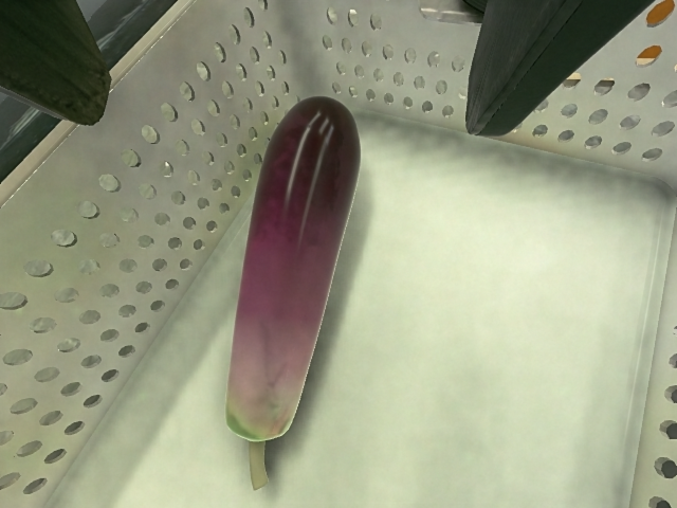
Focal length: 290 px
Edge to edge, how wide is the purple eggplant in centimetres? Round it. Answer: 4 cm
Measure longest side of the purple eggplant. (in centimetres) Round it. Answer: 14 cm
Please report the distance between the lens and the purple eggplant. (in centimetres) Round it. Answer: 11 cm
